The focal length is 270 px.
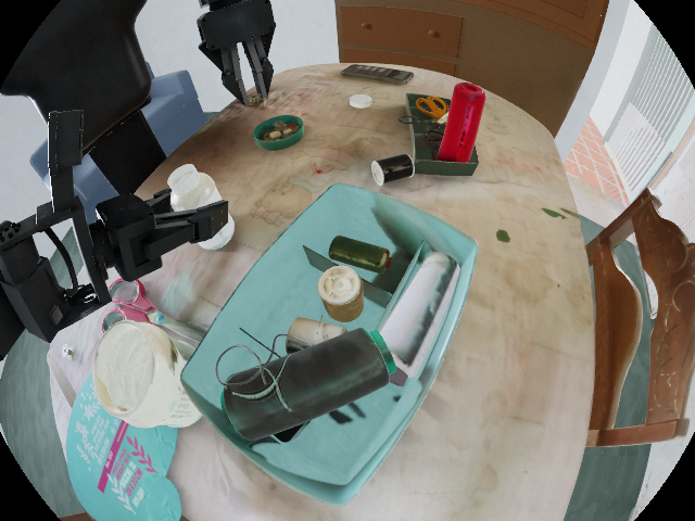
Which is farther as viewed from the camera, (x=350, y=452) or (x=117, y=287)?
(x=117, y=287)

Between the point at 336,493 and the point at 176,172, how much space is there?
321 millimetres

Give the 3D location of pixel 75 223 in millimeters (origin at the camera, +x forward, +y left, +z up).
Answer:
(127, 209, 29)

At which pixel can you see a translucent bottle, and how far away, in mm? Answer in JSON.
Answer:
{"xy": [184, 193], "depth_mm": 227}

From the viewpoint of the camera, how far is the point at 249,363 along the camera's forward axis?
8.72 inches

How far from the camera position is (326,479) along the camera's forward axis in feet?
0.480

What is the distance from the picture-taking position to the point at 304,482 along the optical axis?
5.11 inches

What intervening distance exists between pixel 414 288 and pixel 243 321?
146 mm

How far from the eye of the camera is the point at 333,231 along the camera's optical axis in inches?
11.20

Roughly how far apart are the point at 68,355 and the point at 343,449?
0.402 meters

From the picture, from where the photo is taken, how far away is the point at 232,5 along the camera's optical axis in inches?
6.51

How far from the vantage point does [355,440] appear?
184 millimetres

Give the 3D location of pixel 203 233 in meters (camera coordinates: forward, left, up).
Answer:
(0.231, 0.139, 0.026)

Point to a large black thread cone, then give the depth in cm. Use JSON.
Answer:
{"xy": [313, 393], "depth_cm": 13.9}

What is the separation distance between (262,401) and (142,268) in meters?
0.161

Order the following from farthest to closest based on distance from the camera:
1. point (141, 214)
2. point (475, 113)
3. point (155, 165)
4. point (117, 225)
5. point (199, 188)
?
point (155, 165) > point (475, 113) > point (199, 188) > point (141, 214) > point (117, 225)

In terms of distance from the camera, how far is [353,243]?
25.4 centimetres

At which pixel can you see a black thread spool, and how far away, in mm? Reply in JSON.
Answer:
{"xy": [392, 170], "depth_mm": 307}

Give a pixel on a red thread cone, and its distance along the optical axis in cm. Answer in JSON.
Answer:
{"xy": [467, 130], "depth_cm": 27.6}

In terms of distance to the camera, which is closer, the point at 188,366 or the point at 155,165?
the point at 188,366

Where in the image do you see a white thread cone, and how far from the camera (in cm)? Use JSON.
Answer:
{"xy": [425, 312], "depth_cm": 19.8}

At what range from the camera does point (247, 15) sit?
0.183 metres

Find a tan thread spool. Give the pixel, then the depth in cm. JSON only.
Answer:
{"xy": [335, 294], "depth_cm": 20.8}
